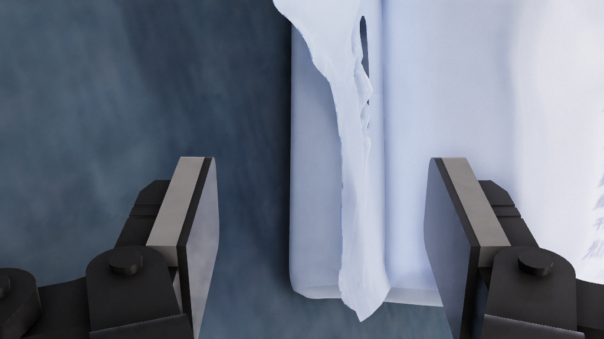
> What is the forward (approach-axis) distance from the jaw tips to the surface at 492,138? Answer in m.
0.030
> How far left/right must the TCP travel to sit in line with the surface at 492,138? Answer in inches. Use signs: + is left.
-1.7
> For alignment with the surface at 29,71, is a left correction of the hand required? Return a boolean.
true
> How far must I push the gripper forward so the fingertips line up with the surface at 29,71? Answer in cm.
2.1
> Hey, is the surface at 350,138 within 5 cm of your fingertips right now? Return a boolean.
true
